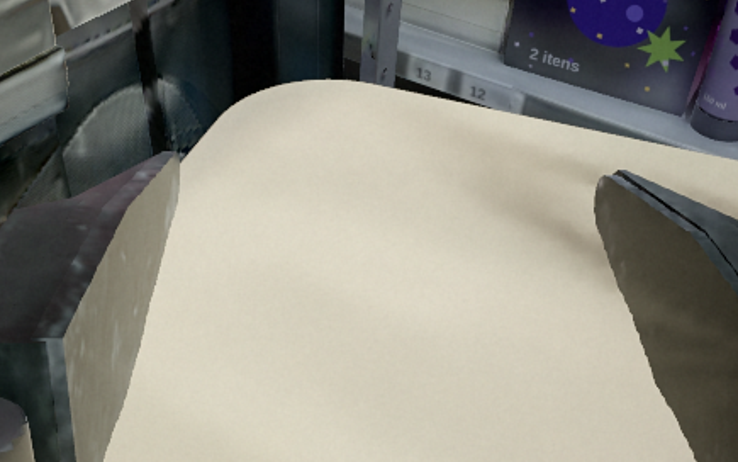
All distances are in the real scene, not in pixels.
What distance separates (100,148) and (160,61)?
0.062 meters

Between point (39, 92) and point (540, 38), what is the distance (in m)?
0.522

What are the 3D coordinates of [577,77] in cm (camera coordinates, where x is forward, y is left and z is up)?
(83.0, -18.7, 13.8)

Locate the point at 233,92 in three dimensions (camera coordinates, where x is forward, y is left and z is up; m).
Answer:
(0.613, 0.092, 0.093)

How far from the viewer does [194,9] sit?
541mm

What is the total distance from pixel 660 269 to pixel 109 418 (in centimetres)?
6.6

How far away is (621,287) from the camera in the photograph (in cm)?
12.5

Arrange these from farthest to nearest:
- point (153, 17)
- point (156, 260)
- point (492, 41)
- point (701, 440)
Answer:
point (492, 41)
point (153, 17)
point (156, 260)
point (701, 440)

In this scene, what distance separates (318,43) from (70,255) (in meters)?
0.543

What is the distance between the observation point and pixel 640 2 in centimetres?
76.6

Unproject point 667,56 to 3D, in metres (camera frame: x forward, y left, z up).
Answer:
(0.780, -0.251, 0.146)

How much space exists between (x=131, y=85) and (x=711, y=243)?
0.471 meters

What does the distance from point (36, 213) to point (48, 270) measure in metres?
0.013

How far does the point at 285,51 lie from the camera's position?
0.588 meters

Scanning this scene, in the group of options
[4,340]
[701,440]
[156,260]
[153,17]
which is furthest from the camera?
[153,17]

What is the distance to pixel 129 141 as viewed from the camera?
0.546 m

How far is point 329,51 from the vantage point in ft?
2.091

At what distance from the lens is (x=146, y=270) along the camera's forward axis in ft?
0.370

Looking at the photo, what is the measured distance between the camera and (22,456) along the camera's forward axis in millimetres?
72

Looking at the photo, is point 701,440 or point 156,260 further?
point 156,260

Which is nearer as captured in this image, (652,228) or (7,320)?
(7,320)

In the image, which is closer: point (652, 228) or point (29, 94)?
point (652, 228)

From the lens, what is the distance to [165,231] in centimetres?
12.5
